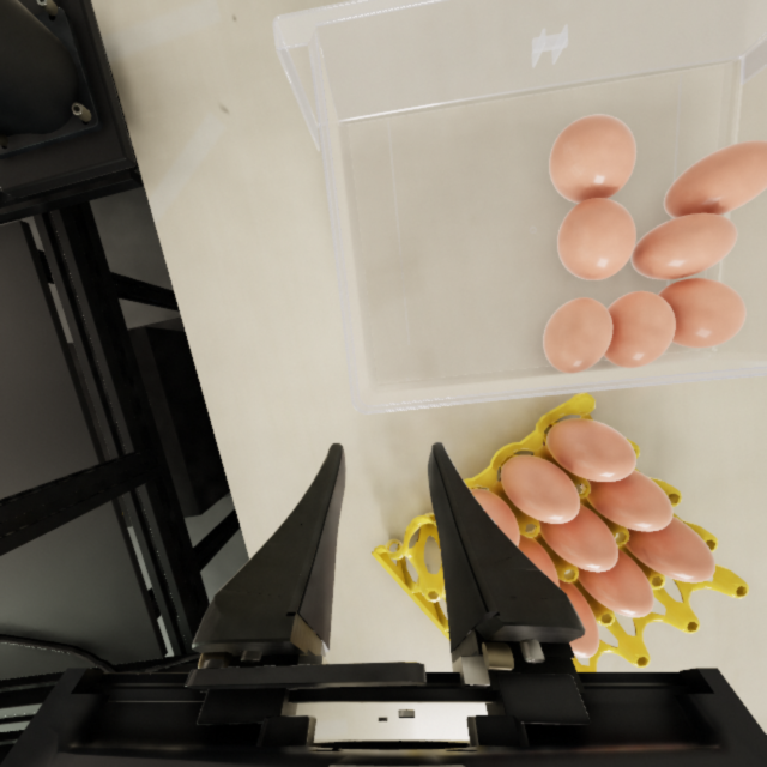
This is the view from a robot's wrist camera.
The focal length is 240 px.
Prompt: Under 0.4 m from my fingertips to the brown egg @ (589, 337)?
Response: Yes.

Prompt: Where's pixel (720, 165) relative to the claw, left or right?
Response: Right.

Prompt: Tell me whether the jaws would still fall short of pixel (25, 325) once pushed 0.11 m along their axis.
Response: Yes.

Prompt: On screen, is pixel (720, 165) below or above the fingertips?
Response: Above.

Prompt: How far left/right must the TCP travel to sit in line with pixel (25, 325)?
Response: 0.363 m left.

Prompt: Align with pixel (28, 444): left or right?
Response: Left.

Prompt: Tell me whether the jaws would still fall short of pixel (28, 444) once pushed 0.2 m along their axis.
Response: No.

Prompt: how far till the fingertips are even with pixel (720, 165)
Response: 0.132 m.

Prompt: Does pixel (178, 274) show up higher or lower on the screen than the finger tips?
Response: Higher.

